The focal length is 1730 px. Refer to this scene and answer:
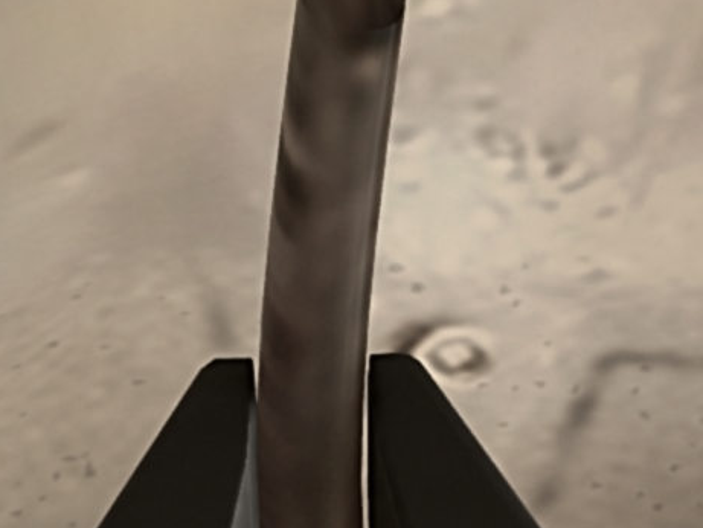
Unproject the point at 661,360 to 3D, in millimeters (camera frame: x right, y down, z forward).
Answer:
(34, 11, 189)

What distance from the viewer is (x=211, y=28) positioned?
0.477 feet

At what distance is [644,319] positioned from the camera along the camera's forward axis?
0.184m

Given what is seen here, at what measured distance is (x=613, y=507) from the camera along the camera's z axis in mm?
205

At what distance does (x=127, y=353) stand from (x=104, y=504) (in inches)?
0.88

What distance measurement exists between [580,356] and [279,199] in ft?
0.326

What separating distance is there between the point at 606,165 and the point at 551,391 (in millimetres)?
35

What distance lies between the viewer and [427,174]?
0.167 m

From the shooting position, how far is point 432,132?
0.536 feet

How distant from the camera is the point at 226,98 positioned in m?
0.155

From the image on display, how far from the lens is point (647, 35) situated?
15.4 cm

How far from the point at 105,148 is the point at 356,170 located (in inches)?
2.58

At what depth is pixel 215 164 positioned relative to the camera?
0.535 feet

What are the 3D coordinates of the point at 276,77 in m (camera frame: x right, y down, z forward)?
(-0.007, -0.017, 0.155)

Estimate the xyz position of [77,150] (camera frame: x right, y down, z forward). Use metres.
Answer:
(-0.024, -0.010, 0.149)

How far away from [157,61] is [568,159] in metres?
0.043

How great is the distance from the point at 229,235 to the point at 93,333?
20 mm

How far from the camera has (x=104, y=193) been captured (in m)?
0.159
